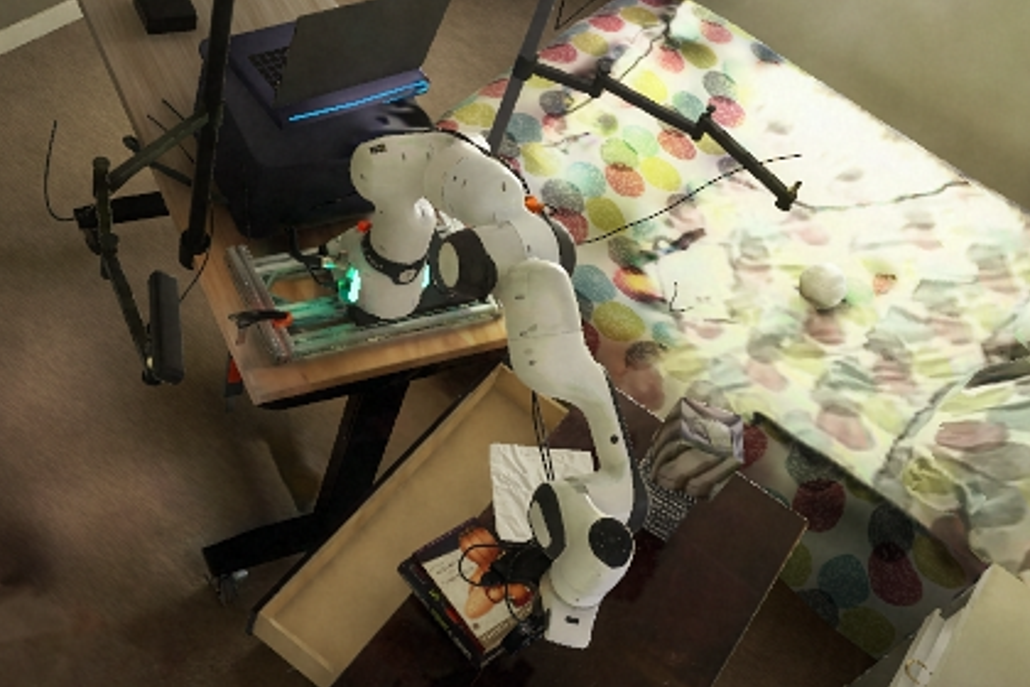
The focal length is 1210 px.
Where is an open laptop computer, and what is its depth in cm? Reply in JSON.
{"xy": [344, 77], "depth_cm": 237.0}
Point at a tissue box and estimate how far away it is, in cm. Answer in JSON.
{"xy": [692, 440], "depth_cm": 203.4}
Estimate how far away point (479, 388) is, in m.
2.415
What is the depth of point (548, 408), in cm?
244.7
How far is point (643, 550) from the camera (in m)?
2.189
